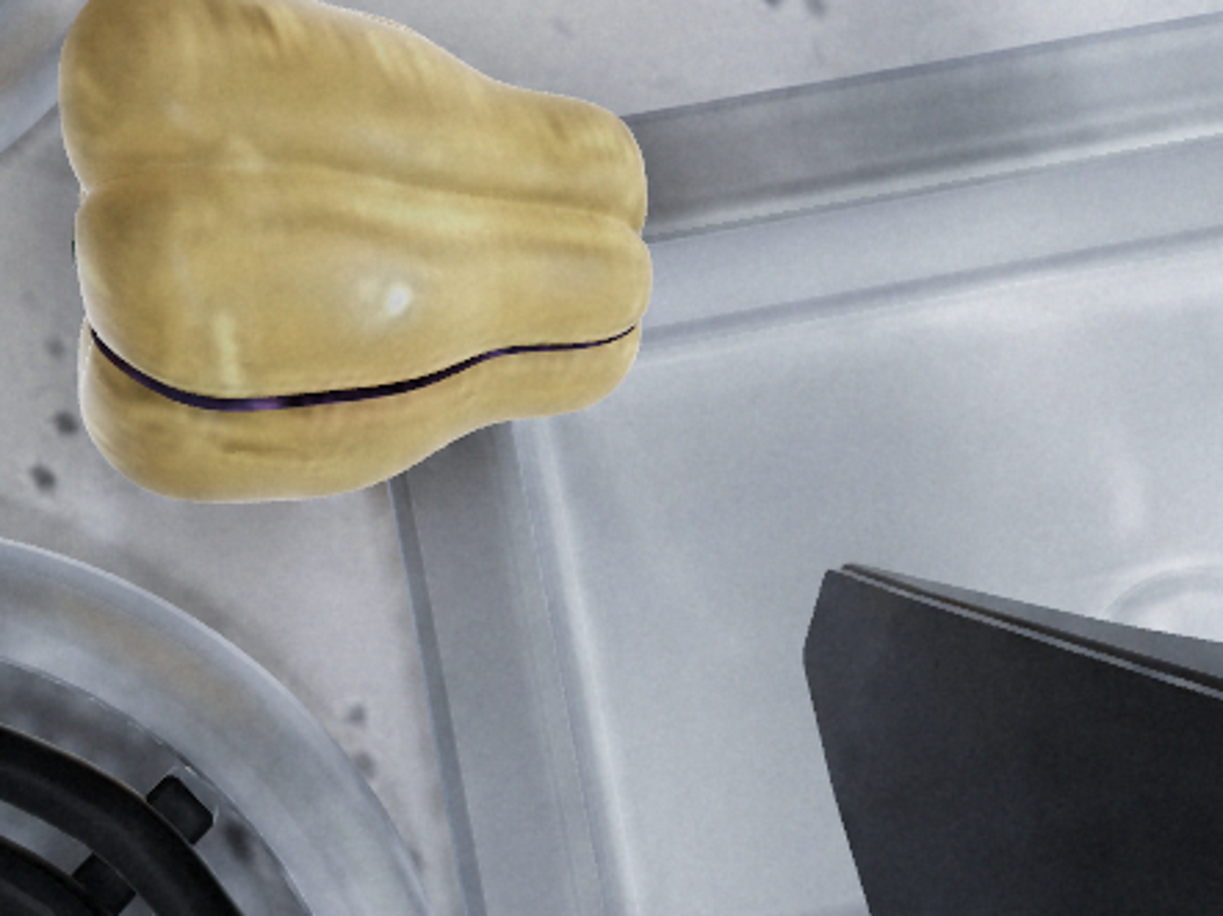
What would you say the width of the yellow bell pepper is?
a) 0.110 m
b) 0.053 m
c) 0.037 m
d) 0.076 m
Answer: b
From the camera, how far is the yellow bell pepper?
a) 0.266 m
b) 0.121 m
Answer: b
